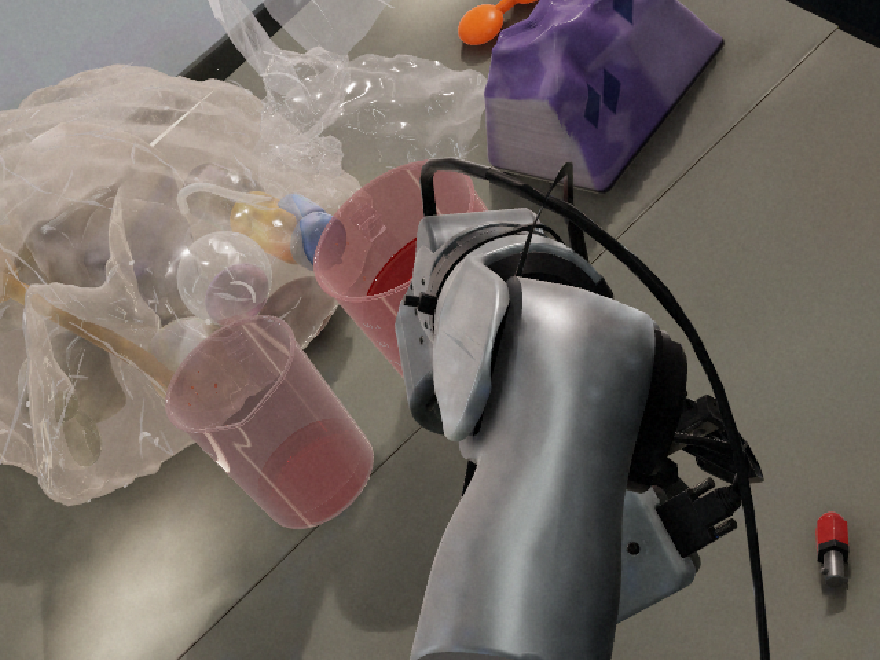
- Is the lamp seen at [831, 556] more than 0.026 m wide, edge to edge?
- no
- What's the distance from my viewpoint to the lamp seen at [831, 556] in m?
- 1.36 m
